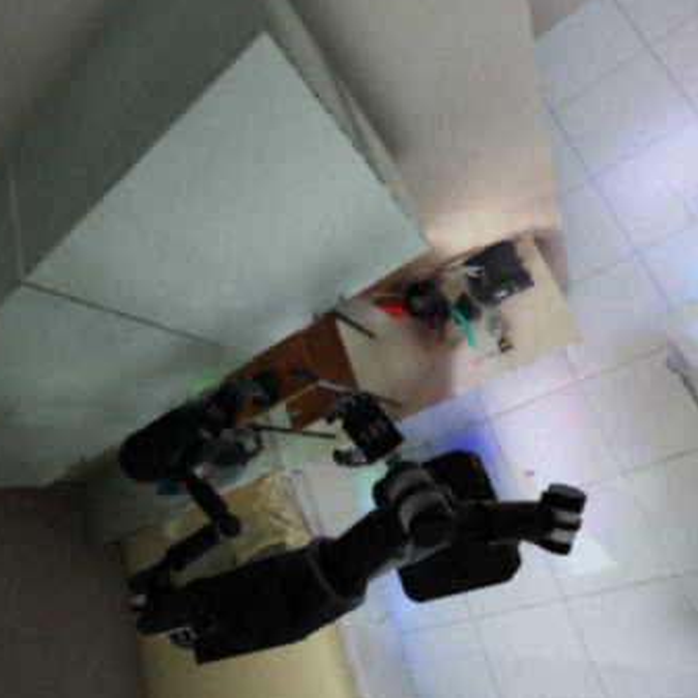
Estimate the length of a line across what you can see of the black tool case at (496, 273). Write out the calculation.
True span ≈ 21.9 cm
Endpoints: (484, 248), (508, 297)
Apparent span = √((508 - 484)² + (297 - 248)²) = 55 px
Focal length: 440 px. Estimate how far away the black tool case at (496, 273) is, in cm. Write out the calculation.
Distance = focal length × true span / apparent span = 440 × 21.9 / 55 = 175.2 cm
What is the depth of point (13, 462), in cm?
156.2
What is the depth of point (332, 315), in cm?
176.1
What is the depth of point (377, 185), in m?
0.857
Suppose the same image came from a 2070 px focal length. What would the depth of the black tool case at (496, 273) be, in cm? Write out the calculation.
Distance = focal length × true span / apparent span = 2070 × 21.9 / 55 = 824.2 cm
